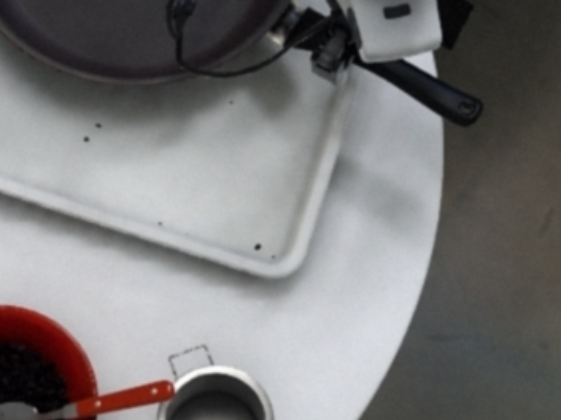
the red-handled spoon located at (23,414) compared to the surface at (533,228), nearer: the red-handled spoon located at (23,414)
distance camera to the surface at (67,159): 5.7 feet
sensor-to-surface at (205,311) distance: 5.6 feet
